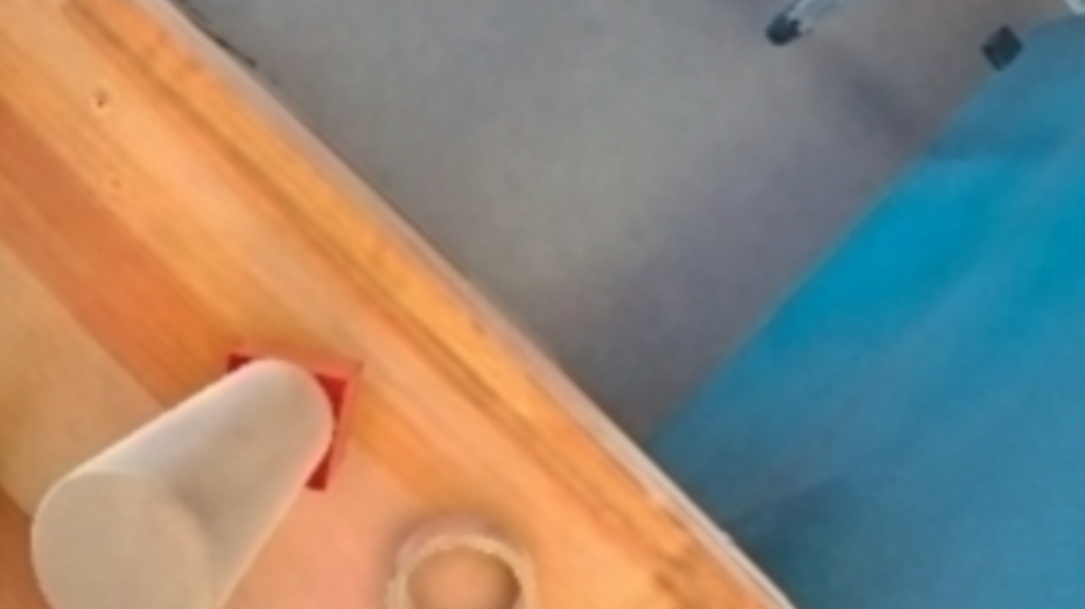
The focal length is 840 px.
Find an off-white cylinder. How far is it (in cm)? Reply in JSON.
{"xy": [169, 530], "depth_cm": 10.4}
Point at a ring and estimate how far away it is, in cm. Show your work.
Position in the image: (411, 554)
Endpoints: (388, 591), (534, 591)
Apparent size = 534 - 388 = 146 px
Physical size ~ 3.9 cm
Depth = focal length * physical size / apparent size = 840 * 3.9 / 146 = 22.4 cm
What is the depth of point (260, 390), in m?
0.160
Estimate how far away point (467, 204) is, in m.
0.742
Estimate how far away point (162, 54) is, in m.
0.209
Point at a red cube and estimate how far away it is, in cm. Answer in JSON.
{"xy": [341, 390], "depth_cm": 19.2}
